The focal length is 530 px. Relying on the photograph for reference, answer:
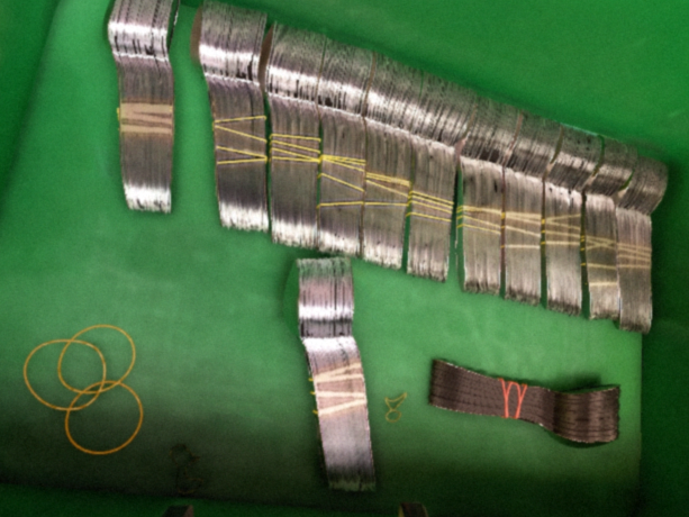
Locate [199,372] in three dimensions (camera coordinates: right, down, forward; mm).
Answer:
(-111, 87, 407)

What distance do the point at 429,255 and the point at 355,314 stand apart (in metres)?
0.083

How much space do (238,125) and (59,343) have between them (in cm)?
21.2

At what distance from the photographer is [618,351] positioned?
52.3 cm

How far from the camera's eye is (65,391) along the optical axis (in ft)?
1.243

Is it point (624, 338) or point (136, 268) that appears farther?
point (624, 338)

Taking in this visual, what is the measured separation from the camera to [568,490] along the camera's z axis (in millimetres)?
480

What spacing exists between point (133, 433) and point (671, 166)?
1.815 feet

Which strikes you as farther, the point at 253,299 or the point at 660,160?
the point at 660,160

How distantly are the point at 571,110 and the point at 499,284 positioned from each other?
0.635 feet

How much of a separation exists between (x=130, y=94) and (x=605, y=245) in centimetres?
44.3

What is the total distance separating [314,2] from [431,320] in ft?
0.929

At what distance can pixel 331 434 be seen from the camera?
411 millimetres

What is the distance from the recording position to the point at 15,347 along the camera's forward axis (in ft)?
1.229

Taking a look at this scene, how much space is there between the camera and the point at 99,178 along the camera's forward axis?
41.1cm

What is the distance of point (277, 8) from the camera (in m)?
0.444

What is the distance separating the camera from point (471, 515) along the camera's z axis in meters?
0.450

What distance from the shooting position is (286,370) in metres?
0.426

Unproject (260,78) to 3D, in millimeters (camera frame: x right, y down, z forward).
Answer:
(-68, -146, 434)

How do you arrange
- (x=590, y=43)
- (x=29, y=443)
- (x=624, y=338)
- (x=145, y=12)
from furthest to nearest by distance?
(x=624, y=338)
(x=590, y=43)
(x=145, y=12)
(x=29, y=443)

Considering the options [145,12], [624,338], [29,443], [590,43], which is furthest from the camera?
[624,338]

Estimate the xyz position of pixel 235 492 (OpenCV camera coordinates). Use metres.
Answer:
(-0.082, 0.176, 0.400)

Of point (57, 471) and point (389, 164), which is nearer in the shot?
point (57, 471)
